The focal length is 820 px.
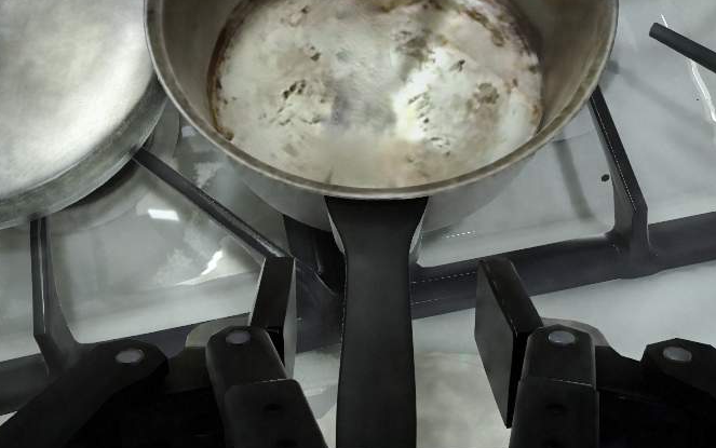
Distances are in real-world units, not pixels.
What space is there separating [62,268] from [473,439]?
0.193 metres

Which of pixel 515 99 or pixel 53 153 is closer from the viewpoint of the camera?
pixel 53 153

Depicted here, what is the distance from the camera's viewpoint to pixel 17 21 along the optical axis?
32.0cm

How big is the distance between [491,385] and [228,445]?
6.9 centimetres

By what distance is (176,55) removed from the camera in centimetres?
29.3

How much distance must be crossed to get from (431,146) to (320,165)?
44 millimetres

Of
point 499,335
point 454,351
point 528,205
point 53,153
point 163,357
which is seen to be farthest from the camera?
point 528,205

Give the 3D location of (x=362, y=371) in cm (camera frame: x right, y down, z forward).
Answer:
(0.1, 4.2, 23.2)

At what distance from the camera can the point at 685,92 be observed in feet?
1.305

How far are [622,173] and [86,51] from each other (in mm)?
211

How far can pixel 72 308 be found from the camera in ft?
1.162

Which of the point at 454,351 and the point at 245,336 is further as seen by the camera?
the point at 454,351

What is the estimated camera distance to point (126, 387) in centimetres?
13.1

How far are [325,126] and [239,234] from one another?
56 millimetres

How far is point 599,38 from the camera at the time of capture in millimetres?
276

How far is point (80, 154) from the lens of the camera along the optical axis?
0.978 ft

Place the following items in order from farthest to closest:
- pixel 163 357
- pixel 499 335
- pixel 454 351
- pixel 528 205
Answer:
1. pixel 528 205
2. pixel 454 351
3. pixel 499 335
4. pixel 163 357

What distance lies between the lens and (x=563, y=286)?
32.6cm

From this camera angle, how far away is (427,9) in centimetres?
35.2

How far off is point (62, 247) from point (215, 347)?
246mm

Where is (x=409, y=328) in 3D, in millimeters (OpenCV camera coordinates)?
(15, 30, 239)

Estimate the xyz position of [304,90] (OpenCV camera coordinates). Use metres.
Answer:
(-0.022, -0.054, 0.334)

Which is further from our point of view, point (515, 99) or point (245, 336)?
point (515, 99)
